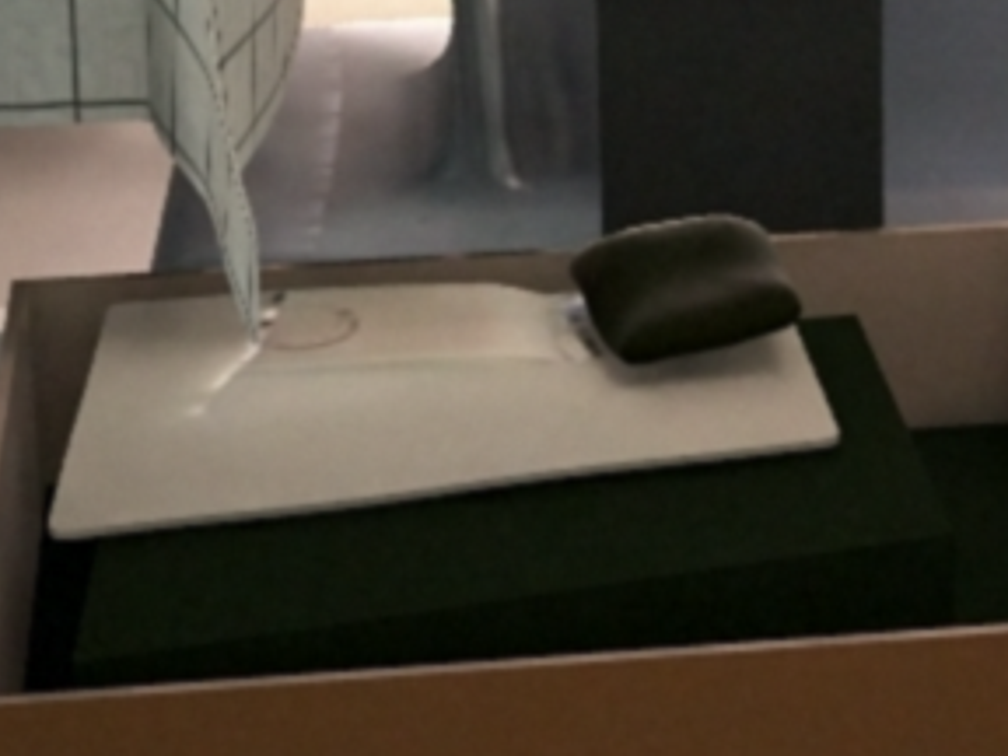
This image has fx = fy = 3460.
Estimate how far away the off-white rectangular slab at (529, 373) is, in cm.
128.3
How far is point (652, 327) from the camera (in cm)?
126.1
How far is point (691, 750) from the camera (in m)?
1.035
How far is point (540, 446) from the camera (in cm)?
119.7
